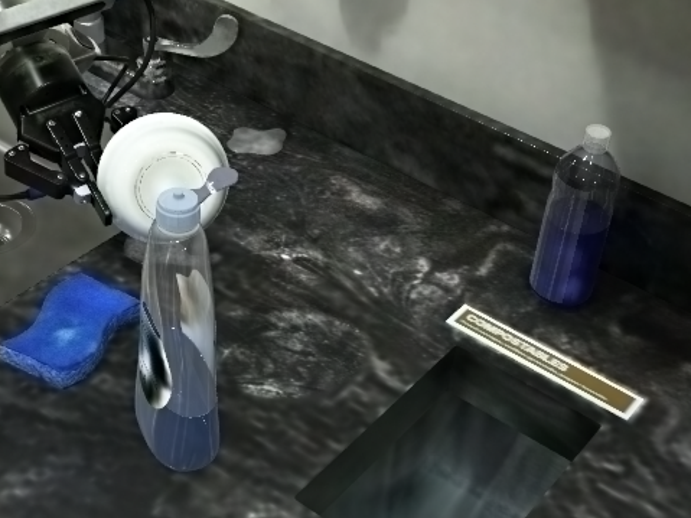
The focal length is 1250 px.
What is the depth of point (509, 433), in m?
1.267
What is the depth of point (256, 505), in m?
0.949
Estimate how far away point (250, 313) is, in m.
1.128
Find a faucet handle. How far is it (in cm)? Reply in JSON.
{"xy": [212, 45], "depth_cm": 138.0}
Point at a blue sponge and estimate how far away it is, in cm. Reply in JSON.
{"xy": [45, 348], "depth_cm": 104.3}
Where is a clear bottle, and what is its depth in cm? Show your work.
Location: (561, 225)
Opposite edges: (542, 218), (607, 233)
Apparent span = sqrt((607 - 542)^2 + (233 - 218)^2) = 67 px
True span ≈ 5.8 cm
Distance from the camera = focal length * true span / apparent span = 1250 * 5.8 / 67 = 108.2 cm
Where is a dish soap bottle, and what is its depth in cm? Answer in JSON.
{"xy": [169, 336], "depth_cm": 89.6}
